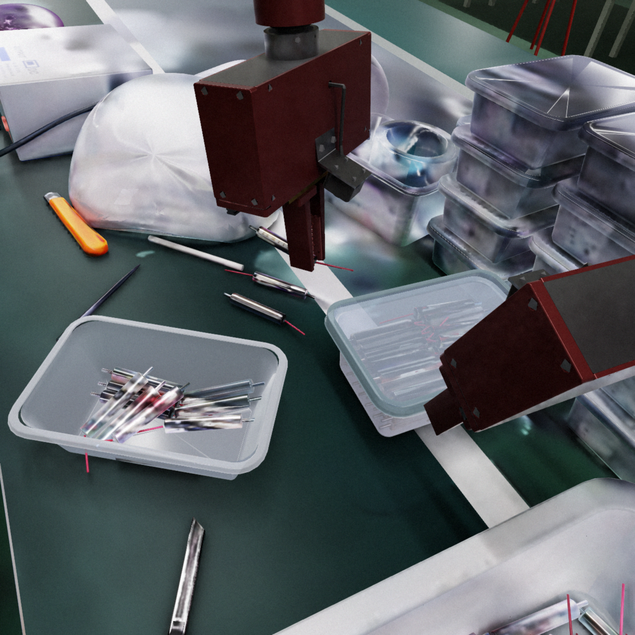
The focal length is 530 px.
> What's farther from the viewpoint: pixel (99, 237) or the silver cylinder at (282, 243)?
pixel (99, 237)
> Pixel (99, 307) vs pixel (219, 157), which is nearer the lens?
pixel (219, 157)
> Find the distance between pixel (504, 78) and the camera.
approximately 476mm
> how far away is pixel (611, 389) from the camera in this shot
approximately 410mm
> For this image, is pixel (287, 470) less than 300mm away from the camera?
no
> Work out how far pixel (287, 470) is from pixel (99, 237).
approximately 337mm
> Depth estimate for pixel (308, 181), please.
approximately 391mm
